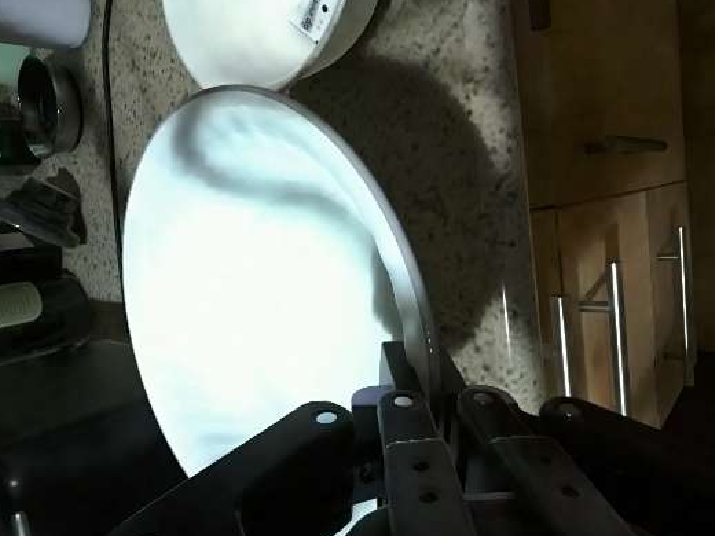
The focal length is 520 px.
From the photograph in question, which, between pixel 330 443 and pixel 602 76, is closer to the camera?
pixel 330 443

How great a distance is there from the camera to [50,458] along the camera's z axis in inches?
11.15

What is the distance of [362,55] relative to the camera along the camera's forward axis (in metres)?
0.295

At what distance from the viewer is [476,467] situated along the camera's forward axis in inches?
4.49

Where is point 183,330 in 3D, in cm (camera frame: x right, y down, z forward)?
(-8.7, 3.1, 26.0)

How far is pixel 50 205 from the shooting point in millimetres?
521

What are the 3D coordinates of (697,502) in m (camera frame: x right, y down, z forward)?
(0.064, 0.044, 0.099)

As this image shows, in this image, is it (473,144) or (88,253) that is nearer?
(473,144)

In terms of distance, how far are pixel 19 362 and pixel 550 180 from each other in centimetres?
47.0

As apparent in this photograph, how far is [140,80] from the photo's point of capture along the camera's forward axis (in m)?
0.443

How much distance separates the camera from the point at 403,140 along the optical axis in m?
0.287

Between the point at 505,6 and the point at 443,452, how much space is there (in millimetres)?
231

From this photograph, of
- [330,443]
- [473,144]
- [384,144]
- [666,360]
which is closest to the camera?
[330,443]

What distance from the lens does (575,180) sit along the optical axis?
0.436m

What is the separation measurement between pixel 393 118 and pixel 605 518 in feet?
0.792

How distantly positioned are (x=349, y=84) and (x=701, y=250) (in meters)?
0.889

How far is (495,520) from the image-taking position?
0.089 m

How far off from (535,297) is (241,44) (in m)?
0.223

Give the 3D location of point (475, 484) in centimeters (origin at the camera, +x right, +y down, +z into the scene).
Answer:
(2.6, 4.8, 11.5)

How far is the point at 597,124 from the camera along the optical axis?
48.6cm

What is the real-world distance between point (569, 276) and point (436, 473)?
363 mm

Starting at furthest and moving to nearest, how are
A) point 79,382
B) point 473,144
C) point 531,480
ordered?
point 79,382 > point 473,144 > point 531,480
